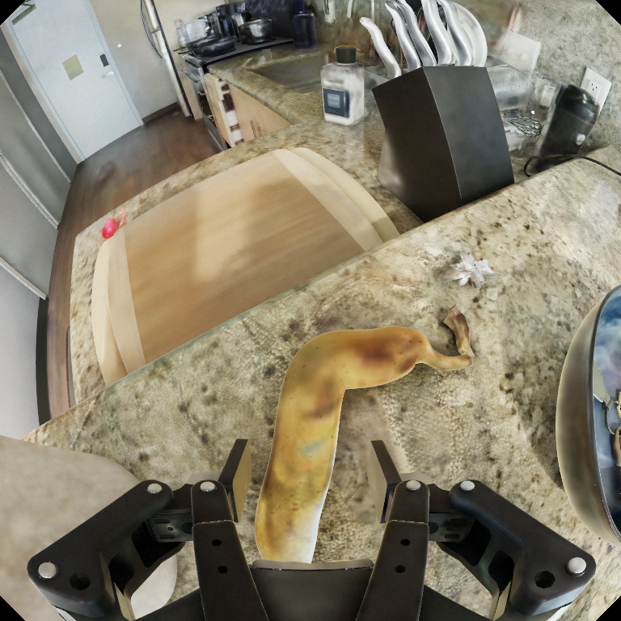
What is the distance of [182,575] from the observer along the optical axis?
12.4cm

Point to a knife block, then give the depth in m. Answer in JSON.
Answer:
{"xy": [462, 137], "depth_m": 0.264}

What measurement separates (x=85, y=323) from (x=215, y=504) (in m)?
0.442

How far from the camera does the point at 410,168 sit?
1.132 feet

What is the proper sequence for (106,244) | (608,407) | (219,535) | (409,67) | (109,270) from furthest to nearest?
(106,244) → (109,270) → (409,67) → (608,407) → (219,535)

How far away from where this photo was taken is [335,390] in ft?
0.494

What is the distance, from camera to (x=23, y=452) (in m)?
0.084

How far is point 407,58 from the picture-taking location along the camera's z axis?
266 mm

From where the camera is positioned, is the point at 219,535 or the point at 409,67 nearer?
the point at 219,535

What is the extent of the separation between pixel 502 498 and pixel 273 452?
112 millimetres

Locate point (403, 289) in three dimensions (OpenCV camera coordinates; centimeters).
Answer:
(7.0, -1.6, 20.9)

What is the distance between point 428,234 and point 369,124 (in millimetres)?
461

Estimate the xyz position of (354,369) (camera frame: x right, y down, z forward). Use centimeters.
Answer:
(2.4, 3.2, 15.3)

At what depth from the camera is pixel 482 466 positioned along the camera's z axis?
144 mm

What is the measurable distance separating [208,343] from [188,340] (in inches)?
4.33

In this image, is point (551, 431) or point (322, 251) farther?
point (322, 251)

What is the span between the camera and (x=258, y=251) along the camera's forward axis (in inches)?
13.54

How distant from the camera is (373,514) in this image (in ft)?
0.460
